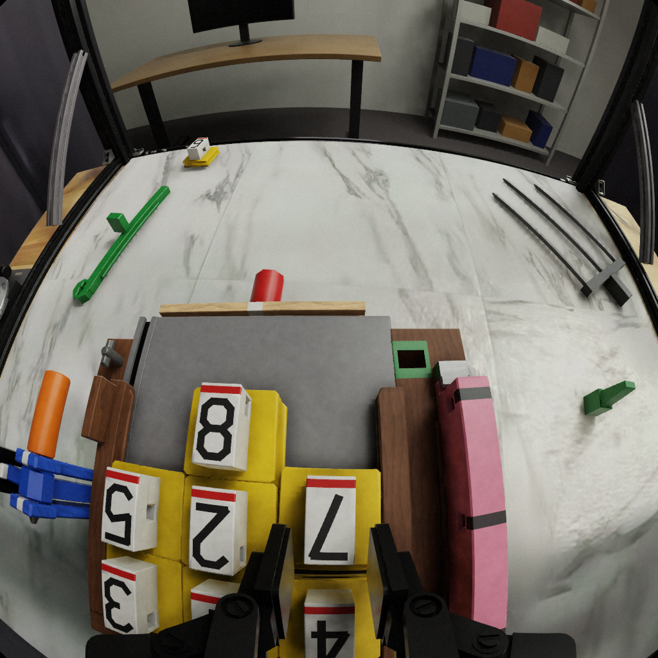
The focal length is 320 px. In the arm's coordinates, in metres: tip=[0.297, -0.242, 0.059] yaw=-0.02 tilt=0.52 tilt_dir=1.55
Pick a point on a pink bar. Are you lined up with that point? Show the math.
Pink bar: pixel (480, 493)
Spot straight below the gripper: (330, 545)
Offset right in the image ≈ 0.066 m
Offset up in the image ≈ 0.020 m
Image right, in the arm's axes = (cos(yaw), sin(yaw)) = (cos(-0.02), sin(-0.02)) = (1.000, -0.020)
Image up, in the arm's axes = (-sin(yaw), cos(yaw)) = (0.020, 1.000)
Move = offset right · image right + offset up · image up = 0.066 · (1.000, -0.020) + 0.020 · (0.020, 1.000) = (0.066, 0.019) m
Target = tip + move = (0.297, -0.242) + (0.066, 0.019) = (0.363, -0.223) m
Distance to move = √(0.066² + 0.019²) = 0.069 m
Lined up (within 0.02 m)? 0.069 ≥ 0.02, so no
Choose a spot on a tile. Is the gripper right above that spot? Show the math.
Tile: pixel (222, 426)
Spot straight below the gripper: (330, 545)
Offset right in the image ≈ -0.047 m
Offset up in the image ≈ 0.052 m
Image right, in the arm's axes = (cos(yaw), sin(yaw)) = (cos(-0.02), sin(-0.02)) = (1.000, -0.020)
Image up, in the arm's axes = (-sin(yaw), cos(yaw)) = (0.020, 1.000)
Move = offset right · image right + offset up · image up = -0.047 · (1.000, -0.020) + 0.052 · (0.020, 1.000) = (-0.046, 0.053) m
Target = tip + move = (0.297, -0.242) + (-0.046, 0.053) = (0.251, -0.189) m
Distance to move = √((-0.046)² + 0.053²) = 0.070 m
Lined up (within 0.02 m)? 0.070 ≥ 0.02, so no
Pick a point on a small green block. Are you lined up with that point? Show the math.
Small green block: pixel (605, 401)
Spot straight below the gripper: (330, 545)
Offset right in the image ≈ 0.259 m
Offset up in the image ≈ 0.072 m
Image right, in the arm's axes = (cos(yaw), sin(yaw)) = (cos(-0.02), sin(-0.02)) = (1.000, -0.020)
Image up, in the arm's axes = (-sin(yaw), cos(yaw)) = (0.020, 1.000)
Move = offset right · image right + offset up · image up = 0.259 · (1.000, -0.020) + 0.072 · (0.020, 1.000) = (0.260, 0.067) m
Target = tip + move = (0.297, -0.242) + (0.260, 0.067) = (0.557, -0.175) m
Distance to move = √(0.260² + 0.067²) = 0.268 m
Lined up (within 0.02 m)? 0.268 ≥ 0.02, so no
